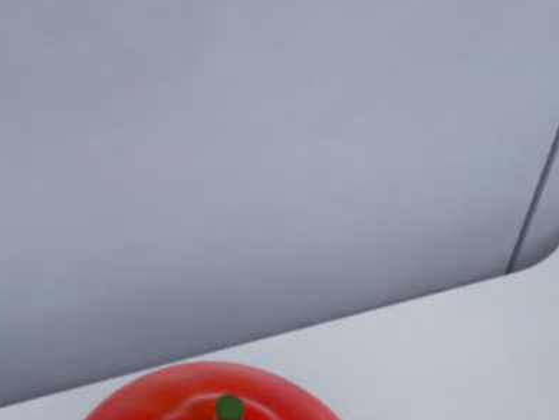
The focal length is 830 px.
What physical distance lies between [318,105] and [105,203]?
0.08 m

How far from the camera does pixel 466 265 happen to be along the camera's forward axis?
388mm

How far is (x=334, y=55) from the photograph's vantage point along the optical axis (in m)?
0.27

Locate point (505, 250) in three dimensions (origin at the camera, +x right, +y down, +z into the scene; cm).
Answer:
(10.3, 1.9, 39.1)

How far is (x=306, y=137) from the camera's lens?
0.29m

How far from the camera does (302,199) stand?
316 mm

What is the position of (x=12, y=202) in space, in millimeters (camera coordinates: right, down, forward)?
(-87, -3, 266)

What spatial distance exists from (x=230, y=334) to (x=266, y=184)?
0.09 metres

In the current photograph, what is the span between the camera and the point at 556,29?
0.999ft

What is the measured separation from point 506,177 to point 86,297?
0.18m

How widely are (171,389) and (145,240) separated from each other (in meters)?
0.12

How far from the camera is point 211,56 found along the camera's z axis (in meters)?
0.26

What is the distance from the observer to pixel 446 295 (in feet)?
1.13

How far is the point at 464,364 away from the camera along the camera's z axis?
1.056ft

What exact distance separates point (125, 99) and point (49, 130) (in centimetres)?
2.5

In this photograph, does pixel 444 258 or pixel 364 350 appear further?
pixel 444 258

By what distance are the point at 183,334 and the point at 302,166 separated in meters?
0.09

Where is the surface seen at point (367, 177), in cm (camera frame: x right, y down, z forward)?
(3.3, -1.2, 32.1)

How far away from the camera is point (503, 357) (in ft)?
1.07
